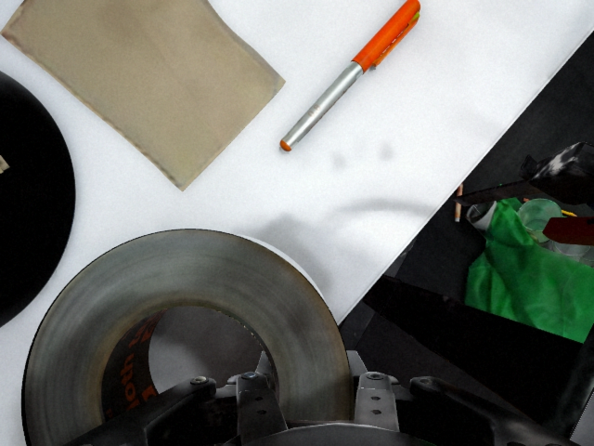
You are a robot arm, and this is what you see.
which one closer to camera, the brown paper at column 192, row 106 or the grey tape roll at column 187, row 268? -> the grey tape roll
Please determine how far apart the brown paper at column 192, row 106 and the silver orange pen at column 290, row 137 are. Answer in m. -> around 0.071 m
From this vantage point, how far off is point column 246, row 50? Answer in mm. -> around 245 mm
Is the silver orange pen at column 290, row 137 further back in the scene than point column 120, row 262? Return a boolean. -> true
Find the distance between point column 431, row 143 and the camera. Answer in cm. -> around 24.9 cm
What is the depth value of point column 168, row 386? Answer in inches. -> around 9.2 in
